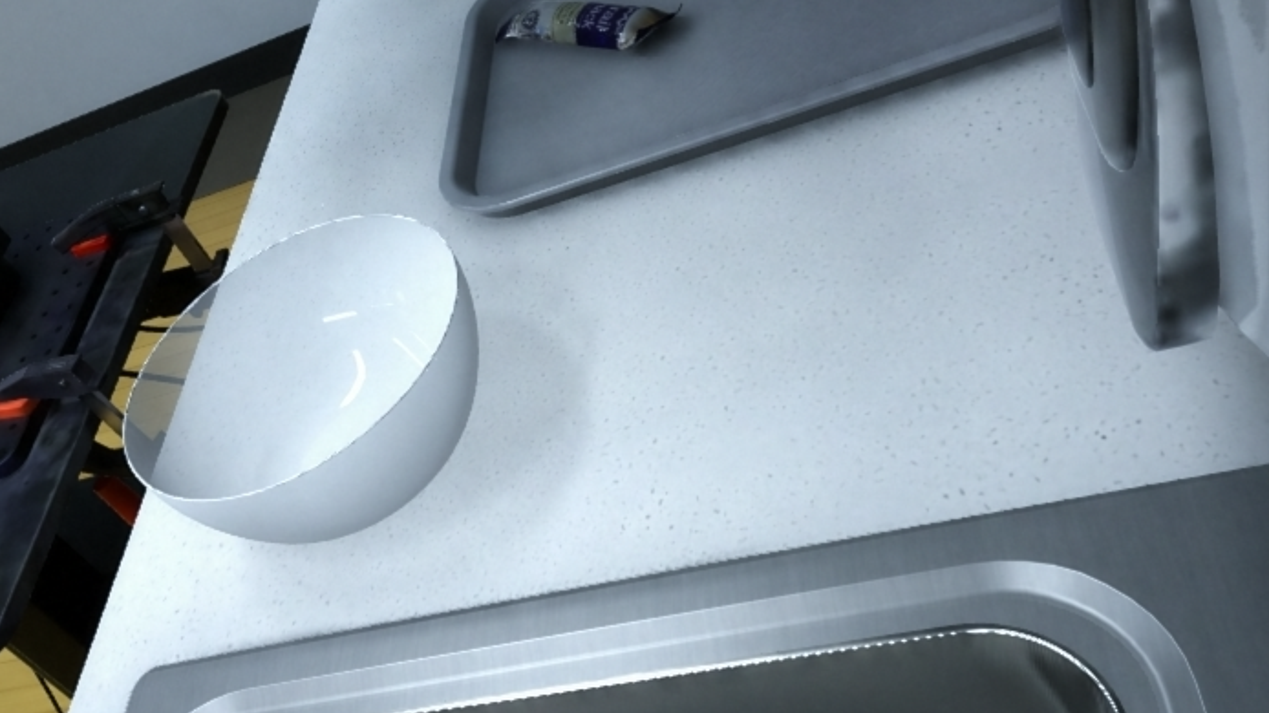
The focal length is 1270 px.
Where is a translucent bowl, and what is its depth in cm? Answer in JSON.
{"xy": [293, 384], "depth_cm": 75.3}
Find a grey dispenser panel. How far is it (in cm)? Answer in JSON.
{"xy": [1140, 39], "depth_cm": 23.8}
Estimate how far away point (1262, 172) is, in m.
0.23
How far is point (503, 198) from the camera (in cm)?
78.5
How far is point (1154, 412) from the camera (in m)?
0.51
